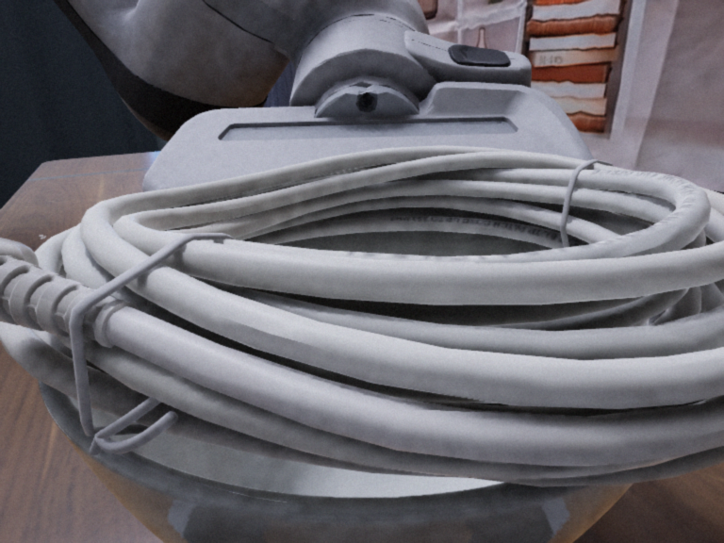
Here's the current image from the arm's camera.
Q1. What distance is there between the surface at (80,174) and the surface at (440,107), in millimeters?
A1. 772 mm

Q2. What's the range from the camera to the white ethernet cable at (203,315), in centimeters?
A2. 5.6 cm

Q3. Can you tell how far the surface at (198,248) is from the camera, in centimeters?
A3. 6.4 cm

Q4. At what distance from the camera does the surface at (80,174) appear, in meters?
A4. 0.832 m

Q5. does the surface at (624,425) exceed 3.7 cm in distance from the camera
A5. yep

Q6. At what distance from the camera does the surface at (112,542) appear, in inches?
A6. 6.8 in

